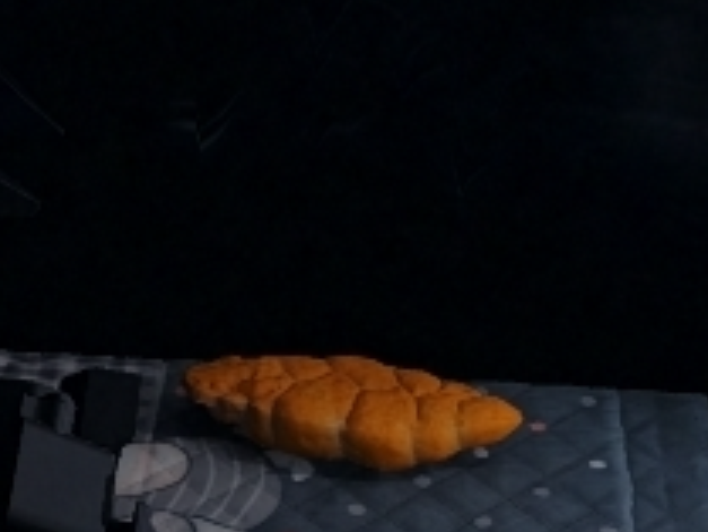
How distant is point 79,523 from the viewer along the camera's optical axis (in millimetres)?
499

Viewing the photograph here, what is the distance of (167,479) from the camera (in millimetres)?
915

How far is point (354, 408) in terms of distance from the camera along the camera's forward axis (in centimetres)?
91.9

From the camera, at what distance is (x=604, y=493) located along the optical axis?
0.924m

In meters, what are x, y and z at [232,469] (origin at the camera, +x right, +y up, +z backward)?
(-0.067, -0.112, -0.927)

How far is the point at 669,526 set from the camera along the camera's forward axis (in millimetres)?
901

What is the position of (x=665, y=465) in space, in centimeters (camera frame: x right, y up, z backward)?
(17.8, -11.4, -95.2)

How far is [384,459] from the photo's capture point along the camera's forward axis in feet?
2.988

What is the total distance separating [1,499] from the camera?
0.496 m

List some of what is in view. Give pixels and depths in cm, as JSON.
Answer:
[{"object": "orange braided bread", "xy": [398, 438], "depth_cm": 90.9}]

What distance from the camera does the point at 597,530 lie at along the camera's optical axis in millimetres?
893
